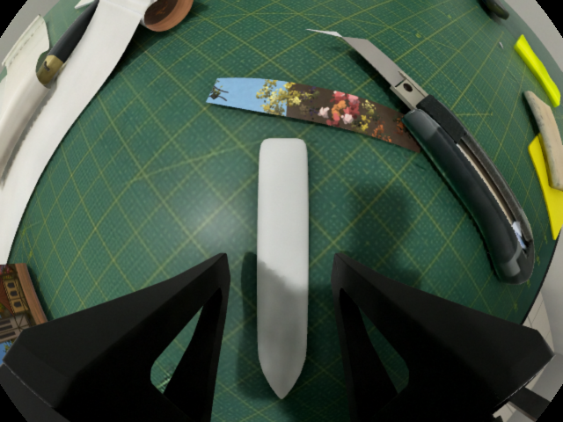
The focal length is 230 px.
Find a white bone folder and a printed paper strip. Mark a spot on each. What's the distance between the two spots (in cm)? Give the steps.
White bone folder: at (286, 163), depth: about 10.6 cm
Printed paper strip: at (351, 117), depth: about 11.1 cm
Difference in the image plane: about 4.5 cm
Depth difference = 11.1 - 10.6 = 0.5 cm
Distance = sqrt(difference in the image plane^2 + depth difference^2) = sqrt(4.5^2 + 0.5^2) = 4.5 cm
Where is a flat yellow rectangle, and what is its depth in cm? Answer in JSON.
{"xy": [533, 156], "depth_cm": 10.8}
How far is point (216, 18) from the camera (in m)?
0.12
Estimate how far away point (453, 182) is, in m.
0.10
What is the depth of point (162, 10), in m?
0.12
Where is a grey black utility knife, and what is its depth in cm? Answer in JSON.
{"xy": [505, 251], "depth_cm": 8.8}
